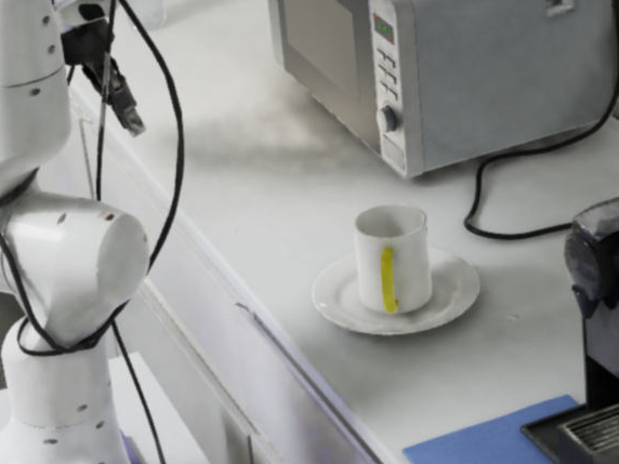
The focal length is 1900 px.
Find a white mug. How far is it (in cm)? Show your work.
Location: (393, 255)
Edge pixels: (357, 260), (429, 255)
Size in pixels = sqrt((429 - 357)^2 + (260 - 255)^2) = 72 px
Real size: about 8.0 cm
Depth = focal length * real size / size in pixels = 1900 * 8.0 / 72 = 211.1 cm
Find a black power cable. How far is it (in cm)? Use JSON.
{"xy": [470, 227], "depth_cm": 225.2}
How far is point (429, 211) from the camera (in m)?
2.33
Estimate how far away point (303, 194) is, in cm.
240.2
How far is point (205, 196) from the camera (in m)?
2.43
